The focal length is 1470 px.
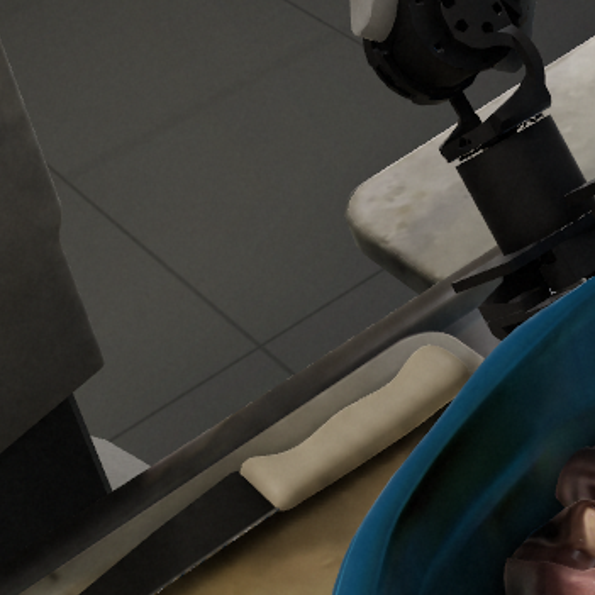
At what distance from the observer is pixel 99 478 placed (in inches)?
42.57

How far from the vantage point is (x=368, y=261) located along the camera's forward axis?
2.277m

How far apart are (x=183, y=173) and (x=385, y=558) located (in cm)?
201.0

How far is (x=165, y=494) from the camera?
80.6 centimetres

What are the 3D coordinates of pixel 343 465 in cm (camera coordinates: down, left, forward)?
(8.7, -2.4, 76.7)

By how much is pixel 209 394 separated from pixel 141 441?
0.119 m

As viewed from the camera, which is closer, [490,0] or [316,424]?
[490,0]

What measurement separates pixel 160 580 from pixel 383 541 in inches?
8.09

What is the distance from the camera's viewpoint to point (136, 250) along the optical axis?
2400 millimetres

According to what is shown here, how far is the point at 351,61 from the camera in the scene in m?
2.704

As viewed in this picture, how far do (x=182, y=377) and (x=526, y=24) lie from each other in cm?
144.4

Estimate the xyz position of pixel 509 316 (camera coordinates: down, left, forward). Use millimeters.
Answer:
(10, -109, 755)

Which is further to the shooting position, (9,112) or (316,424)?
(9,112)

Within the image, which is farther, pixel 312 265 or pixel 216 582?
pixel 312 265

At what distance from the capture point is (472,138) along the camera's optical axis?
743mm

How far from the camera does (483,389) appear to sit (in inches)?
24.08

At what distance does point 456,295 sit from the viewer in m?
0.880

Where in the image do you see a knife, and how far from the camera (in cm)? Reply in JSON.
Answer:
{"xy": [233, 514], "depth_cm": 75.8}
